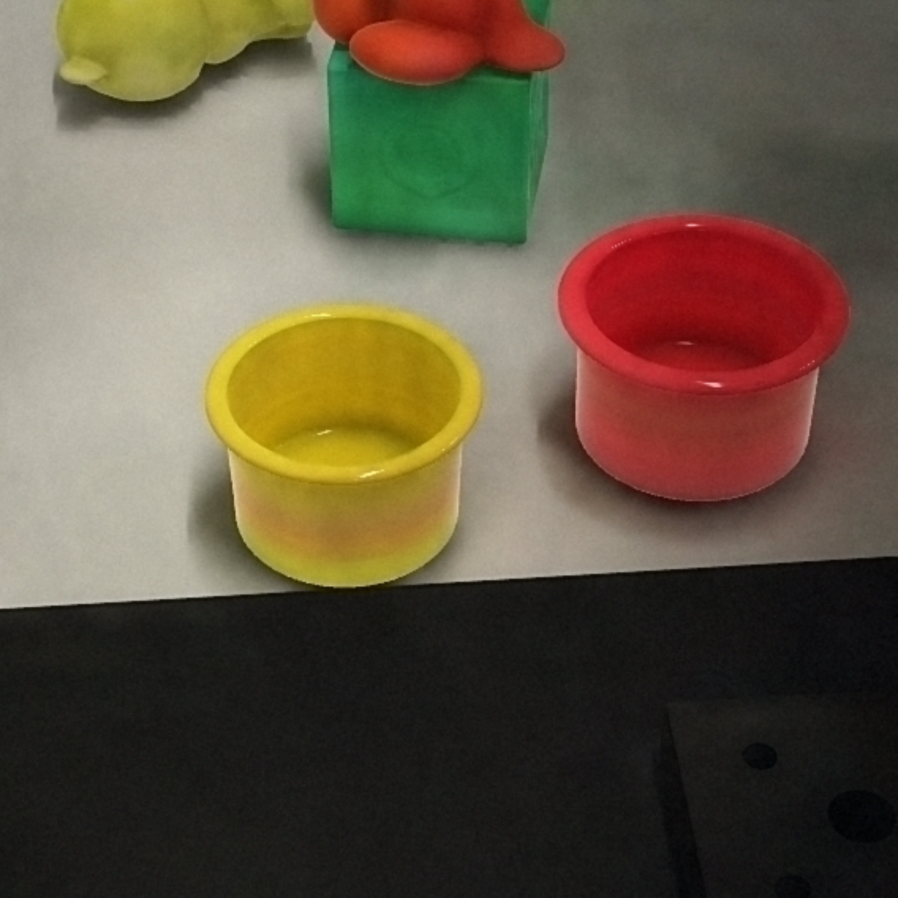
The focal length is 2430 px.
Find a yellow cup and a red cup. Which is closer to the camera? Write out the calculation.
Yellow cup: at (383, 497), depth ~ 54.8 cm
Red cup: at (729, 348), depth ~ 62.0 cm
Compare the depths: 54.8 < 62.0
Answer: yellow cup
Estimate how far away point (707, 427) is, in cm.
56.8
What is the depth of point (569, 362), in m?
0.630
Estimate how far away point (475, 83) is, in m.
0.636
